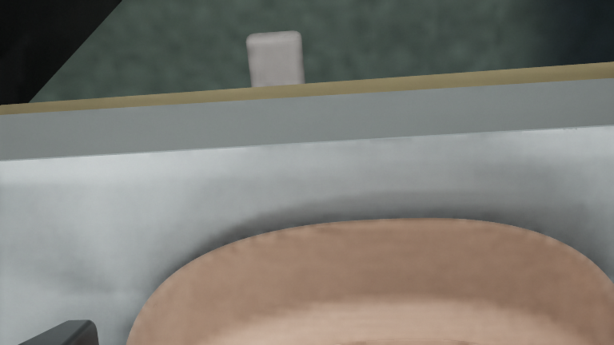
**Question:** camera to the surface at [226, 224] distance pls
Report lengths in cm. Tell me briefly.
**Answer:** Roughly 11.2 cm from the viewpoint.

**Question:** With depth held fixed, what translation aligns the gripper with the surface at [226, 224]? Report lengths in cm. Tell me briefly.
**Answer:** 2.3 cm to the left and 1.7 cm up.

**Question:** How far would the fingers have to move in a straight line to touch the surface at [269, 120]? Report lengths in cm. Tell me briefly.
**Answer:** I'd put it at 4.0 cm.

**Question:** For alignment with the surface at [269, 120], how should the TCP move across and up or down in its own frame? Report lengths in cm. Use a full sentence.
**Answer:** It's 1.6 cm to the left and 3.3 cm up in the gripper's frame.

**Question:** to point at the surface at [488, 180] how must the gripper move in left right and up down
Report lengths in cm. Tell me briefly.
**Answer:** 1.9 cm to the right and 2.6 cm up, roughly.

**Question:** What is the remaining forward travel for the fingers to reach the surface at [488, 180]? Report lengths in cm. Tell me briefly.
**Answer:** That'd be 0.6 cm.

